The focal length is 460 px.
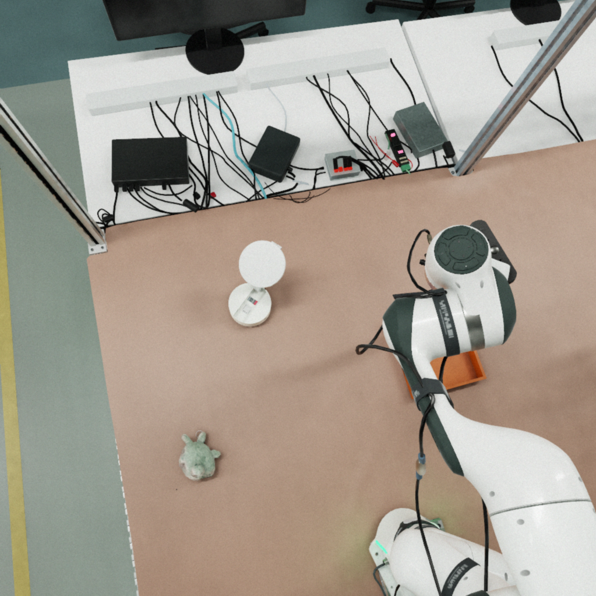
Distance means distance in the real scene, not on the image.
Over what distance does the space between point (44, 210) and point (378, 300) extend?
167.1 cm

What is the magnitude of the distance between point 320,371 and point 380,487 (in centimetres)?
34.0

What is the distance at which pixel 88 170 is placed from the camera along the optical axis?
1411 millimetres

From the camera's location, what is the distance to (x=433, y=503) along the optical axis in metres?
1.210

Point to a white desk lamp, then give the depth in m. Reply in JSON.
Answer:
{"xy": [255, 268], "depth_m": 1.140}

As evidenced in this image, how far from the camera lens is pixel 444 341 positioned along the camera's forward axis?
63.7 cm

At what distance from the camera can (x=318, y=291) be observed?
135.2 cm

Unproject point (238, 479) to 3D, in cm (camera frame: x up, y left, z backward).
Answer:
(-46.9, 15.4, -118.7)

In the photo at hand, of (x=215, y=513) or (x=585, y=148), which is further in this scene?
(x=585, y=148)

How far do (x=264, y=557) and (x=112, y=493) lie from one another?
95.2 cm

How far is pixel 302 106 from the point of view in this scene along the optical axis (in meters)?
1.544

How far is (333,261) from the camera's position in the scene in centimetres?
138.3

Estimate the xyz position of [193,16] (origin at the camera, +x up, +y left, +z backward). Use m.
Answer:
(0.851, 0.316, -1.383)

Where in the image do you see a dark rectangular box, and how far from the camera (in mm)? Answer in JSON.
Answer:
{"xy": [267, 153], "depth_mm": 1432}

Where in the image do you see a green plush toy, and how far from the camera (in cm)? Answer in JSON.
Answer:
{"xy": [191, 458], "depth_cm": 113.8}

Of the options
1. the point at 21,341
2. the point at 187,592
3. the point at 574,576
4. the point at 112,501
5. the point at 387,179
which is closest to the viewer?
the point at 574,576

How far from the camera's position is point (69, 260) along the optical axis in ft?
6.816

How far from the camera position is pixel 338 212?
1432 mm

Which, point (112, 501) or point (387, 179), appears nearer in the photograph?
point (387, 179)

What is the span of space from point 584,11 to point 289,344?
0.999 metres
